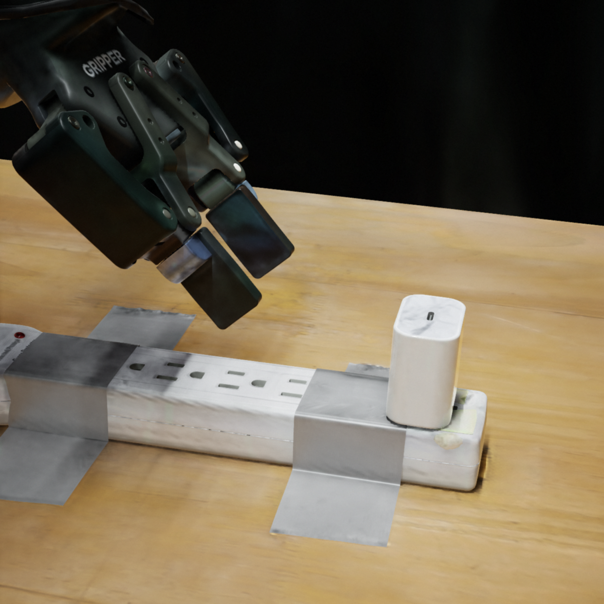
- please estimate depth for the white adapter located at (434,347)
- about 473 millimetres
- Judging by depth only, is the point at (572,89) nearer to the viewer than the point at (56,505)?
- nope
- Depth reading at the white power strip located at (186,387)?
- about 517 millimetres
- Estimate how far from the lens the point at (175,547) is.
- about 457 millimetres
